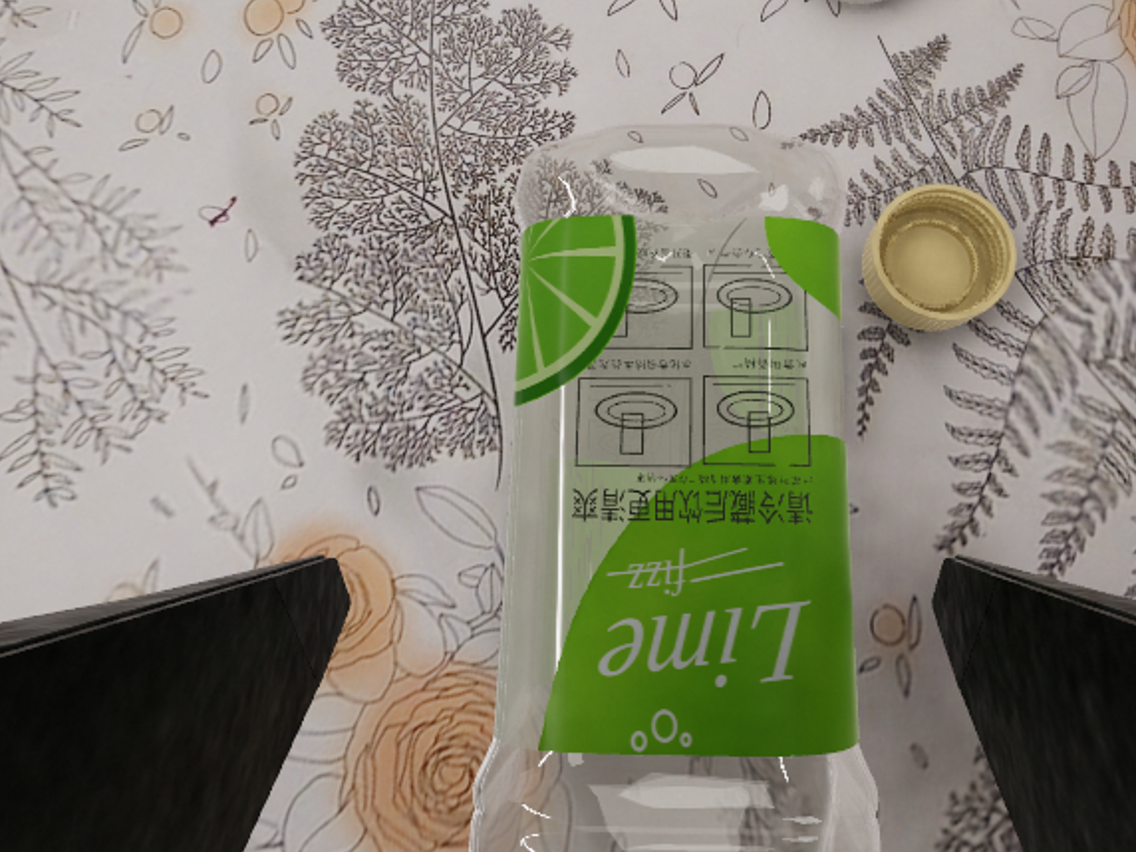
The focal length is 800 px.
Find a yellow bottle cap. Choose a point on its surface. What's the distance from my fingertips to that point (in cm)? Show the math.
Where the fingertips would meet: pixel (634, 544), depth ≈ 12.1 cm
Yellow bottle cap: pixel (916, 255), depth ≈ 18.1 cm
Forward = object depth - fingertip depth = 18.1 - 12.1 = 6.0 cm
Right of the fingertips ≈ 6.2 cm
Down from the fingertips ≈ -5.0 cm
Distance = sqrt(forward^2 + right^2 + down^2) = sqrt(6.0^2 + 6.2^2 + (-5.0)^2) = 10.0 cm
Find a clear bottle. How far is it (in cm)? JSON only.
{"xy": [686, 797], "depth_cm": 10.5}
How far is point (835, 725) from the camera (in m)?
0.11
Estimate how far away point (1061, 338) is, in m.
0.18
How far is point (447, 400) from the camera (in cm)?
17.8
